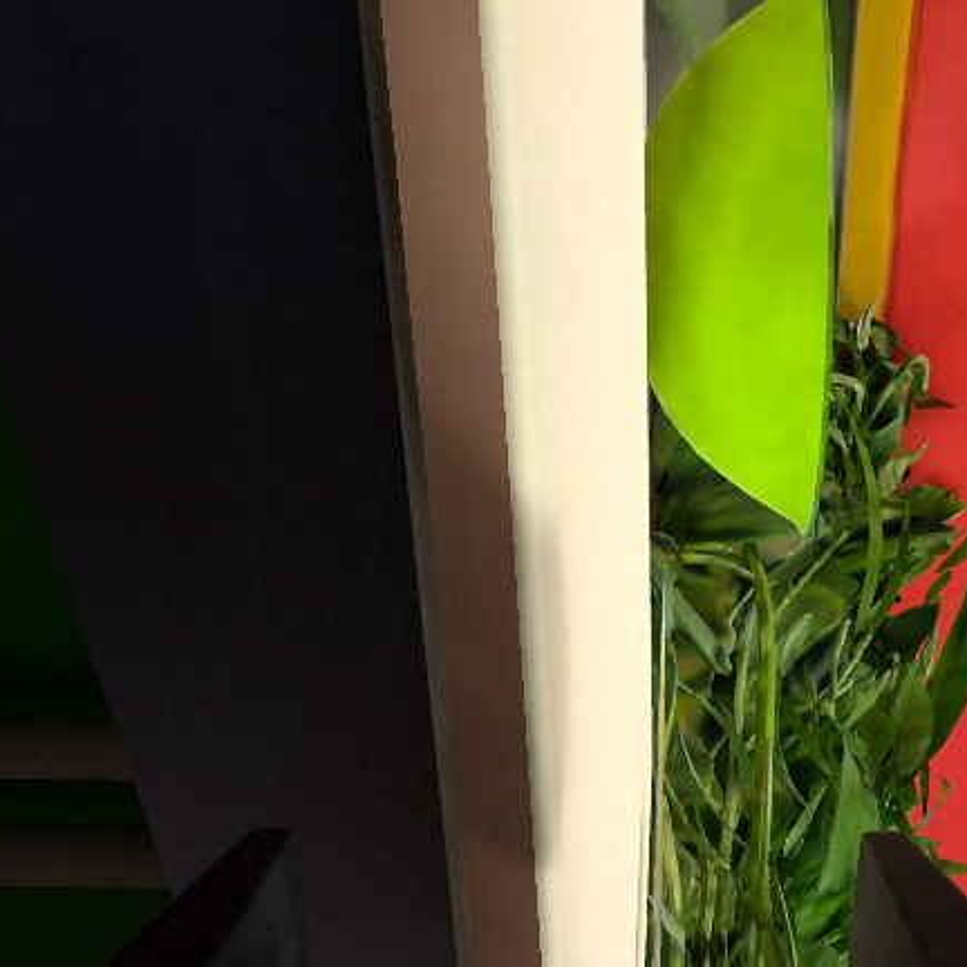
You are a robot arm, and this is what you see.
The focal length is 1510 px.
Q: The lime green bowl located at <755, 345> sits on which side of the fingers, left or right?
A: Right, that's it.
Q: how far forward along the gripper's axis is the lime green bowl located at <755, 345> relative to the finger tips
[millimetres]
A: 311mm more.
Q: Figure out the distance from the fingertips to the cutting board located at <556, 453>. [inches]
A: Around 1.3in to the cutting board located at <556, 453>.
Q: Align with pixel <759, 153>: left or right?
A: Pretty sure it's right.
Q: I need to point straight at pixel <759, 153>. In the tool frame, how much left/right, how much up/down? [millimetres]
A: Go 43mm right and 46mm down.
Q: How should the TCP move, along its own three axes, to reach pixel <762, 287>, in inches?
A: Move 1.7in right, 3.1in down and 12.3in forward.
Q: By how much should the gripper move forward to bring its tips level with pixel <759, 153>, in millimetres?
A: 330mm.
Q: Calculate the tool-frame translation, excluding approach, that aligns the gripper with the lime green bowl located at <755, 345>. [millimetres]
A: Move 42mm right and 95mm down.
